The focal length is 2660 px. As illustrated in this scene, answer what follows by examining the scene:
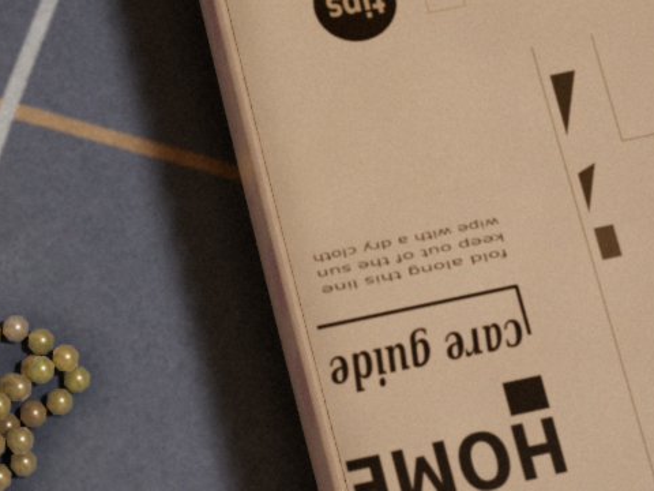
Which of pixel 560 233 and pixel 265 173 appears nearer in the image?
pixel 265 173

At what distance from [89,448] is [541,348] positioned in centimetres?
9.9

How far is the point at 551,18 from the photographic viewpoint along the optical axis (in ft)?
1.949

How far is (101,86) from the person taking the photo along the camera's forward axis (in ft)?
1.929

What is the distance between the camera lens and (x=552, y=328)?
1.872 feet

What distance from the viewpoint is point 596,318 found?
572mm

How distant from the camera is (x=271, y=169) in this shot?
578 mm

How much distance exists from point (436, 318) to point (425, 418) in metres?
0.022

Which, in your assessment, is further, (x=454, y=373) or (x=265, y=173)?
(x=454, y=373)

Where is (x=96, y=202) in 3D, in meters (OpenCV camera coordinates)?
(-0.050, -0.009, 0.579)

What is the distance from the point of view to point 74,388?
56.1cm

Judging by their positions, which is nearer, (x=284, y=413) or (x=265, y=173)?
(x=265, y=173)

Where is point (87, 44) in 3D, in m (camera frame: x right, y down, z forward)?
(-0.053, -0.045, 0.591)

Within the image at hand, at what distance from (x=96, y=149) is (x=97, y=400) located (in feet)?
0.186

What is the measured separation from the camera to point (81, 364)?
0.568 m

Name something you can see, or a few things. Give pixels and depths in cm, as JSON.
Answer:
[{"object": "open tin box", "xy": [320, 452], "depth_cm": 54.0}]

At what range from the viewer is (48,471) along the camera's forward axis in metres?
0.560
